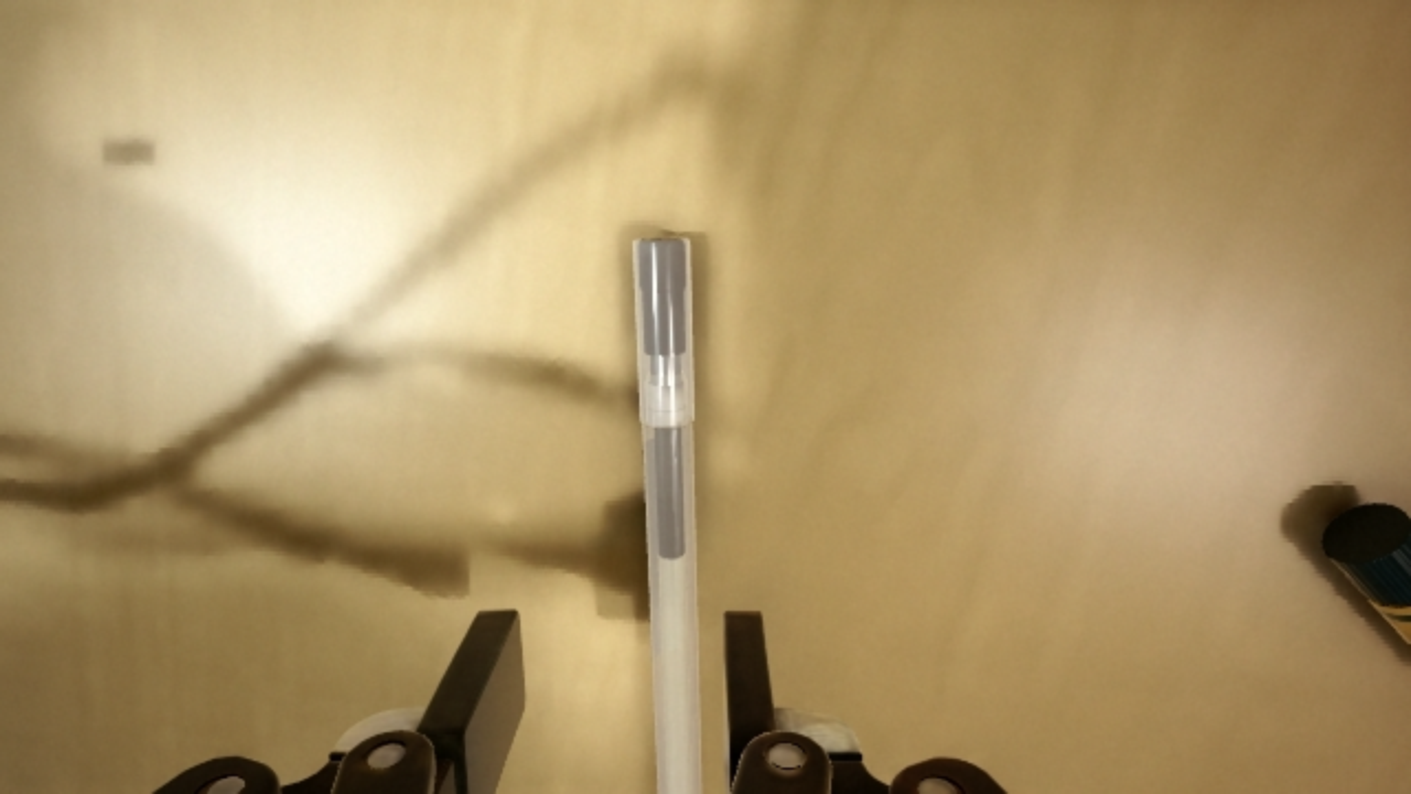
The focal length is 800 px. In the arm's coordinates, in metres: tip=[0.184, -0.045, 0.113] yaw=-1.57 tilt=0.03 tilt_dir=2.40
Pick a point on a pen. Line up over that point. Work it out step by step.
Pen: pixel (680, 770)
Going straight down, the gripper lands at: (637, 584)
Gap right in the image: about 0.010 m
Gap up in the image: about -0.040 m
Image right, in the arm's axes = (cos(yaw), sin(yaw)) = (cos(-1.57), sin(-1.57)) = (0.001, -1.000)
Image up, in the arm's axes = (-sin(yaw), cos(yaw)) = (1.000, 0.001)
Move = gap right * image right + gap up * image up = 0.010 * (0.001, -1.000) + (-0.040) * (1.000, 0.001) = (-0.040, -0.010) m
Goal = tip + move = (0.184, -0.045) + (-0.040, -0.010) = (0.144, -0.055) m
Length of the move = sqrt((-0.040)^2 + (-0.010)^2) = 0.041 m
Lined up to begin with (within 0.02 m)? 0.041 >= 0.02, so no
